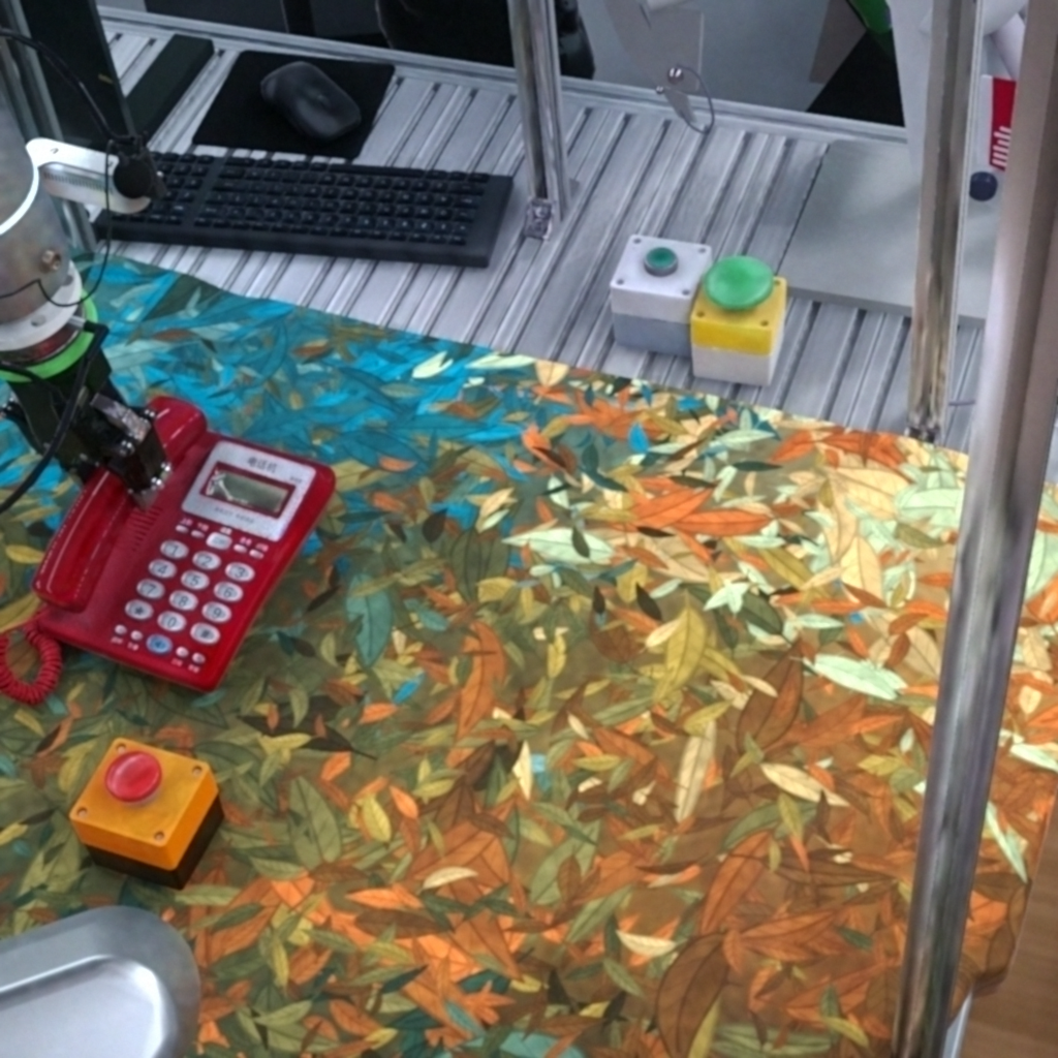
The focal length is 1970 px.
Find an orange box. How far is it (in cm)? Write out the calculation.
Location: (172, 805)
Opposite edges: (82, 792), (214, 834)
Apparent size = √((214 − 82)² + (834 − 792)²) = 139 px
Physical size ≈ 10.0 cm
Depth = focal length × physical size ÷ apparent size = 1970 × 10.0 ÷ 139 = 141.7 cm
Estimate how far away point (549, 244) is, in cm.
179.6
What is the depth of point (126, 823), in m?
1.348
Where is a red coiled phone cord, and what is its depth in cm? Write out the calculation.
Location: (49, 684)
Opposite edges: (30, 617), (30, 706)
Apparent size = 706 − 617 = 89 px
Physical size ≈ 7.0 cm
Depth = focal length × physical size ÷ apparent size = 1970 × 7.0 ÷ 89 = 154.9 cm
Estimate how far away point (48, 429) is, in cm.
142.0
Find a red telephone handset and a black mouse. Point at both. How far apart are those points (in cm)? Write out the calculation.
Red telephone handset: pixel (86, 542), depth ≈ 148.1 cm
Black mouse: pixel (333, 107), depth ≈ 191.0 cm
Offset across the image ≈ 44.3 cm
Depth offset = 191.0 − 148.1 = 42.9 cm
Distance = √(offset across the image² + depth offset²) = √(44.3² + 42.9²) = 61.7 cm
